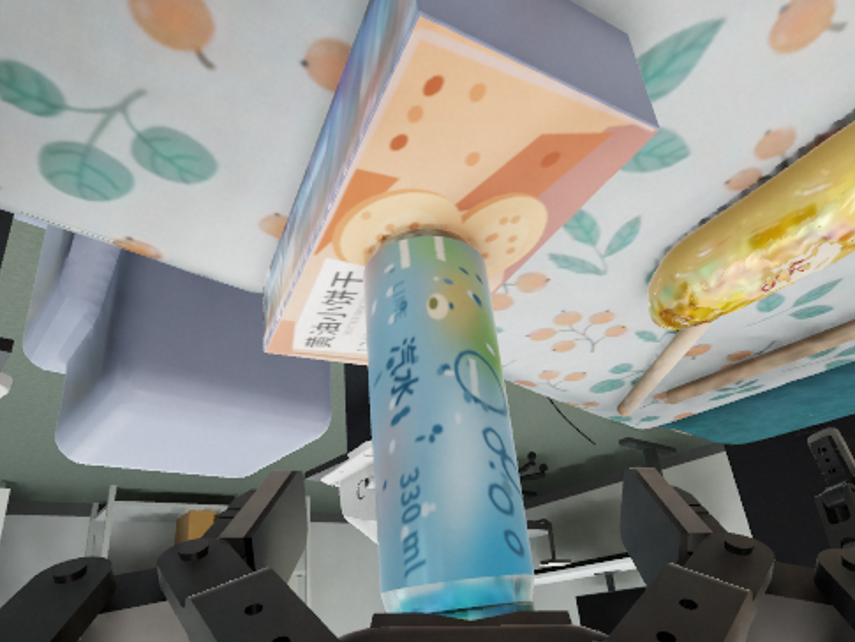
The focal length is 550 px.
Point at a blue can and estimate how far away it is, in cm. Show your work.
Location: (460, 431)
Edge pixels: (372, 428), (511, 421)
Size in the image = √((511 − 372)² + (428 − 421)²) = 139 px
True size ≈ 5.1 cm
Depth = focal length × true size / size in the image = 550 × 5.1 / 139 = 20.2 cm
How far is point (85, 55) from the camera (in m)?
0.191
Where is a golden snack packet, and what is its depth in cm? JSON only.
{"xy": [795, 217], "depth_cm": 27.3}
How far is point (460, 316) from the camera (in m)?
0.205
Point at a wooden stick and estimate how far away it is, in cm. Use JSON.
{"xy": [654, 378], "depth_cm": 49.7}
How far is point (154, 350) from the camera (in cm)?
45.2
